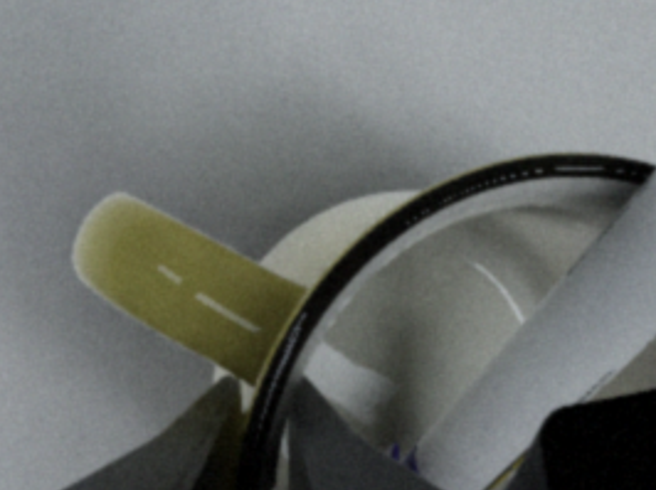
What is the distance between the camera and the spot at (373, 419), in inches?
7.3 in
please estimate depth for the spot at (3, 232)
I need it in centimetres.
17.4 cm
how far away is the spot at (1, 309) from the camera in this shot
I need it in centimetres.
17.4 cm
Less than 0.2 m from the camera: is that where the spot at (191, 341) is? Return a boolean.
true
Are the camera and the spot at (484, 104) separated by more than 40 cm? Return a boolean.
false
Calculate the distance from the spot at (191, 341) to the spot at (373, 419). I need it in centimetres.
8.4 cm
